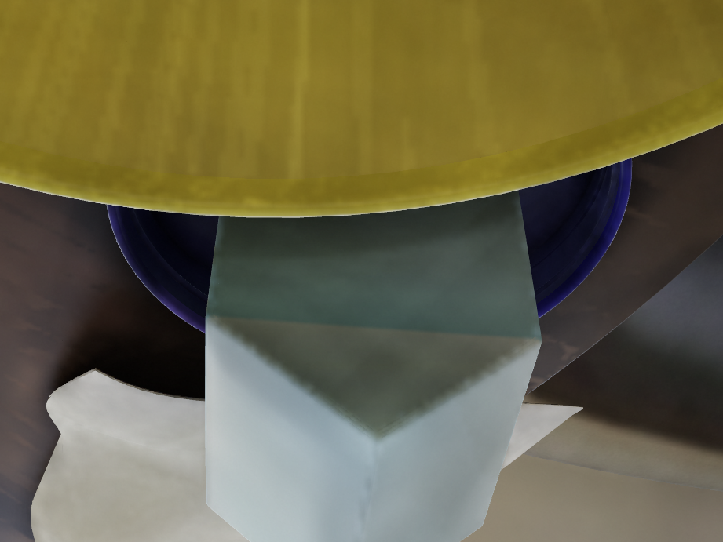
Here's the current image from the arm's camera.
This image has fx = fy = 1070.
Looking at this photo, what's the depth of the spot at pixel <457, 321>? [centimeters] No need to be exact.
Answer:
Its depth is about 15 centimeters.
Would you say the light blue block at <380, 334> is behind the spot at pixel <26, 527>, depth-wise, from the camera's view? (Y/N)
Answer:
N
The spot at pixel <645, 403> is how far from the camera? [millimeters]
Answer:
Close to 806 millimeters.
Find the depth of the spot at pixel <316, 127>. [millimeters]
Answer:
Roughly 123 millimeters from the viewpoint.
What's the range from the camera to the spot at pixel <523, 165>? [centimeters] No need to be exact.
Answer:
Its depth is about 12 centimeters.
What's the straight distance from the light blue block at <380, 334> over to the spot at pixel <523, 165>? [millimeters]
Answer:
Around 41 millimeters.
